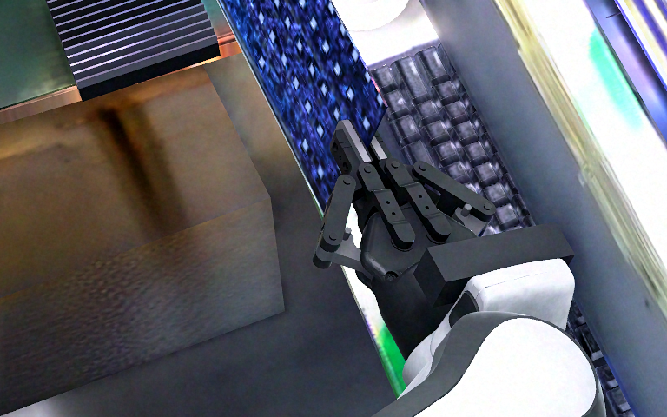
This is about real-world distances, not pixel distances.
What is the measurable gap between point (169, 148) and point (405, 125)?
0.59 metres

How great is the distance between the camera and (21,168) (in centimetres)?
210.2

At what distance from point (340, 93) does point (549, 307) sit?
8.93 inches

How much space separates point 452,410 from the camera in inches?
40.73

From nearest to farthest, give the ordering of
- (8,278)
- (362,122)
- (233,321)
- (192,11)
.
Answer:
1. (362,122)
2. (192,11)
3. (8,278)
4. (233,321)

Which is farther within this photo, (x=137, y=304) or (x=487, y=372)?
(x=137, y=304)

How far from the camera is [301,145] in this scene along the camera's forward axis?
4.580ft

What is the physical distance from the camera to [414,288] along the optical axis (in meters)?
1.24

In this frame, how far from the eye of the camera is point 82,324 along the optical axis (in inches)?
84.04

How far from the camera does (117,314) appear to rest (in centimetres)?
214.5

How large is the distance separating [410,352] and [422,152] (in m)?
0.34

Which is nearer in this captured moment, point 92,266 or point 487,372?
point 487,372

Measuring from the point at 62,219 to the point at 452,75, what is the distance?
61.7cm

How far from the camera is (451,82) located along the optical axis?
157.3 centimetres

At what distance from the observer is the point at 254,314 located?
88.67 inches

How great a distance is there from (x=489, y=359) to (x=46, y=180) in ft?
3.62

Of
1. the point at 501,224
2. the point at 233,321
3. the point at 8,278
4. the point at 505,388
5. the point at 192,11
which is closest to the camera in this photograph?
the point at 505,388

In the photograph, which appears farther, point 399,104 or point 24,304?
point 24,304

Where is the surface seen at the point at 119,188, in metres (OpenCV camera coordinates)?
(-0.214, -0.020, 2.085)

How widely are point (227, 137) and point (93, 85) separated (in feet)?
0.86

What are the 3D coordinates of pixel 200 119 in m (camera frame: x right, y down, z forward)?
(-0.136, -0.091, 2.120)

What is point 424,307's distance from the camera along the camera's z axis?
1232 mm

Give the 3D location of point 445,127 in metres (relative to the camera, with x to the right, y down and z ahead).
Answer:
(0.084, -0.061, 1.563)
